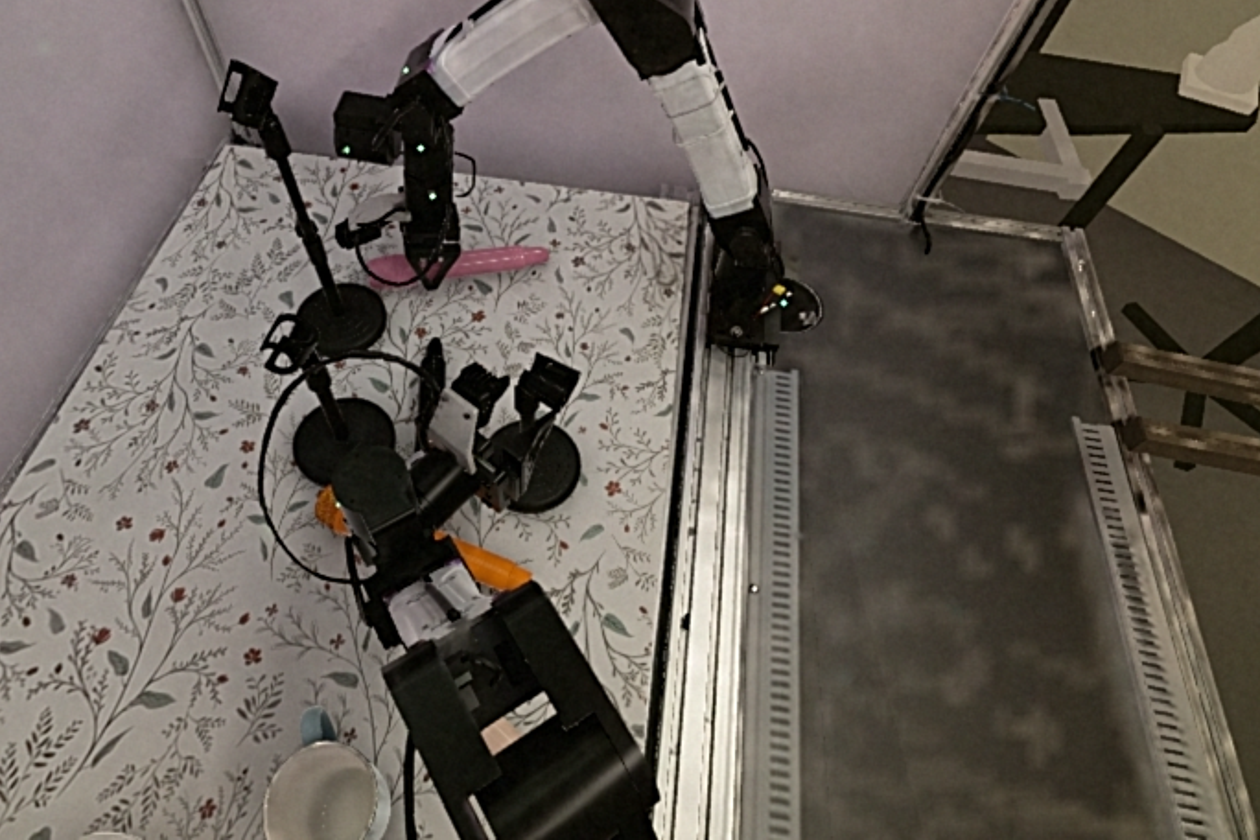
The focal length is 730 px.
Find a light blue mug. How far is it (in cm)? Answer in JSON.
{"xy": [345, 805], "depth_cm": 62.7}
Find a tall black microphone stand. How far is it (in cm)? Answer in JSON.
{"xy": [343, 332], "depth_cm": 88.7}
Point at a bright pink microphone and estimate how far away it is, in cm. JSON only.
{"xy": [531, 255], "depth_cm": 96.0}
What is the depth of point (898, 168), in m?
1.009
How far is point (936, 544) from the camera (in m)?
0.776
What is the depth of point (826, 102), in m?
0.948
